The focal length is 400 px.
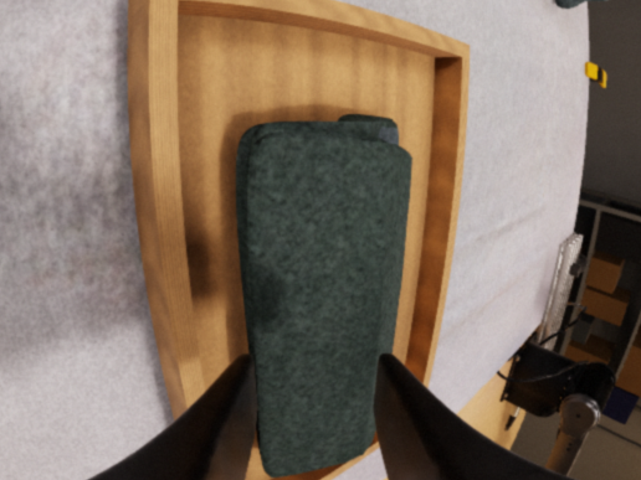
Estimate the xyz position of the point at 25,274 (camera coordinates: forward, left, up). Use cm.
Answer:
(10.2, 9.5, -1.0)

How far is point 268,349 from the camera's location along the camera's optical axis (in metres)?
0.138

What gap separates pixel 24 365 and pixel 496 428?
2.270 ft

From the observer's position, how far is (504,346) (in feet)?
1.415

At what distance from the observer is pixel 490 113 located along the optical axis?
0.860 feet

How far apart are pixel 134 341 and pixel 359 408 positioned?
9.8 cm

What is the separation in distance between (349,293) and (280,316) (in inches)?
1.04

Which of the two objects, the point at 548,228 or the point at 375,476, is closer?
the point at 375,476

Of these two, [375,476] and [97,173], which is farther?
[375,476]

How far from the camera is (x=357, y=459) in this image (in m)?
0.215

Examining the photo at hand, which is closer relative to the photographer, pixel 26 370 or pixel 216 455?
pixel 216 455

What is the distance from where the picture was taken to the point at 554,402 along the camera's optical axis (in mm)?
454

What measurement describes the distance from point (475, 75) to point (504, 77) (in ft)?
0.166

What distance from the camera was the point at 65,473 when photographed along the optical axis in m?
0.122

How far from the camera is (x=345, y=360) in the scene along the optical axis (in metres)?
0.150

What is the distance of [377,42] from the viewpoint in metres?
0.161

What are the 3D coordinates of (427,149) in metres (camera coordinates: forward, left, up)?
(0.204, -0.058, 0.049)
